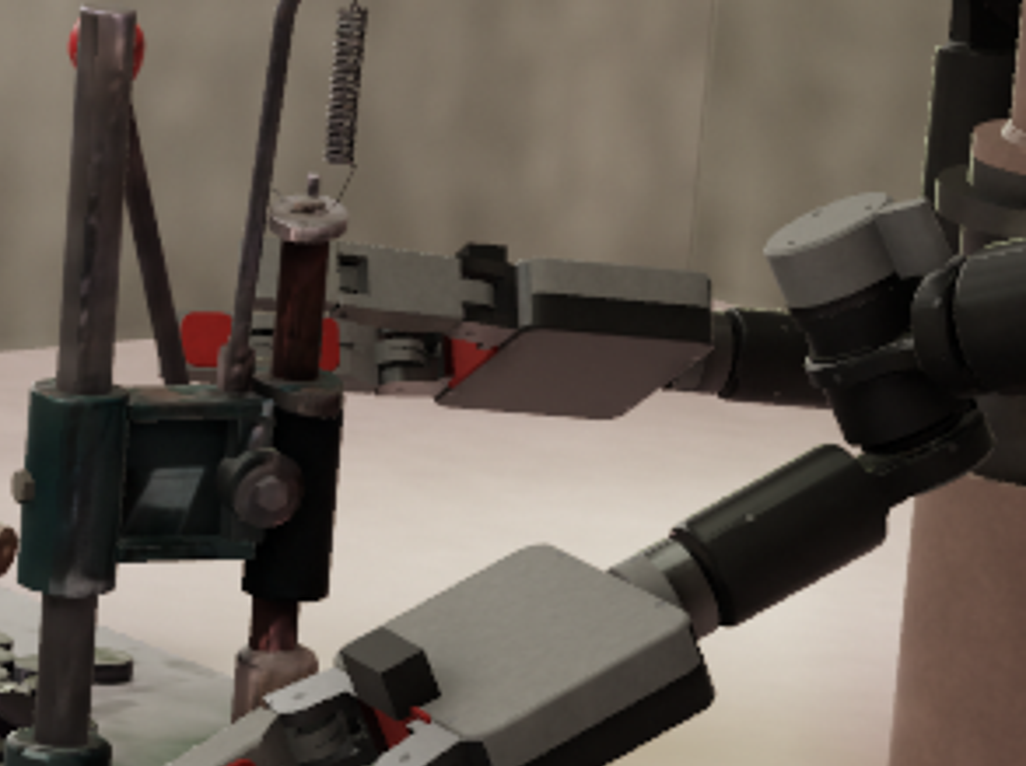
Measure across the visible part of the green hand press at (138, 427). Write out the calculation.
Actual size: about 14.4 cm
Edge pixels: (28, 418), (339, 444)
Apparent size = sqrt((339 - 28)^2 + (444 - 418)^2) = 312 px
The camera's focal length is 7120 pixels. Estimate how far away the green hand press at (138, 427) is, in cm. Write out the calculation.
Distance = focal length * actual size / apparent size = 7120 * 14.4 / 312 = 328.6 cm
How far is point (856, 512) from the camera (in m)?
3.048
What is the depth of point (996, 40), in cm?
383.6
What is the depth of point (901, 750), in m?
3.463
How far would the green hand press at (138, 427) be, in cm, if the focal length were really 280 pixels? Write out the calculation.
Distance = focal length * actual size / apparent size = 280 * 14.4 / 312 = 12.9 cm
